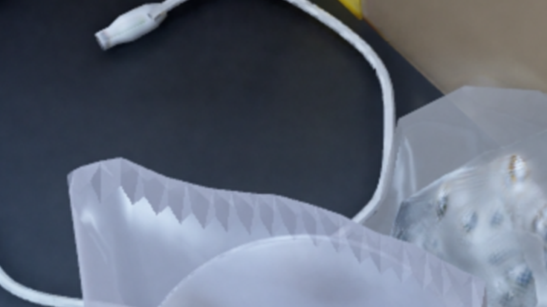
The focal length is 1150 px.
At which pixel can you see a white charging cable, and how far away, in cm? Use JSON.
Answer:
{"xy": [144, 19], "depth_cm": 49.7}

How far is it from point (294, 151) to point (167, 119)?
0.06 meters

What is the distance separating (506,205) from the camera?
0.39 meters

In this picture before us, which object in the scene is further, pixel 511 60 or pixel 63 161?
pixel 63 161

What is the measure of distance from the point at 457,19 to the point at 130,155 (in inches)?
5.58

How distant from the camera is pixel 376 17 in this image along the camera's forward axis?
486 millimetres

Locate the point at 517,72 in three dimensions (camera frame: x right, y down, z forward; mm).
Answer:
(88, -29, 415)

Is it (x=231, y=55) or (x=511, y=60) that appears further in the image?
(x=231, y=55)

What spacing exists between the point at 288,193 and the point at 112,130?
8.0cm

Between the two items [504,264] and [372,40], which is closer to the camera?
[504,264]

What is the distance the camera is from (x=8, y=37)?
20.15 inches

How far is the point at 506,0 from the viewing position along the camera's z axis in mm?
399

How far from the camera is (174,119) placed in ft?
1.56

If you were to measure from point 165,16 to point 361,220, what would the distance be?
13.5 centimetres

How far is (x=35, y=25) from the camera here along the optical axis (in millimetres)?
514

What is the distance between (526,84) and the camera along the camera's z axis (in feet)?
1.36

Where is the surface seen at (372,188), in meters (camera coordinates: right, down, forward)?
(0.038, 0.014, 0.448)

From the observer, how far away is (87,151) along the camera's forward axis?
47.2cm
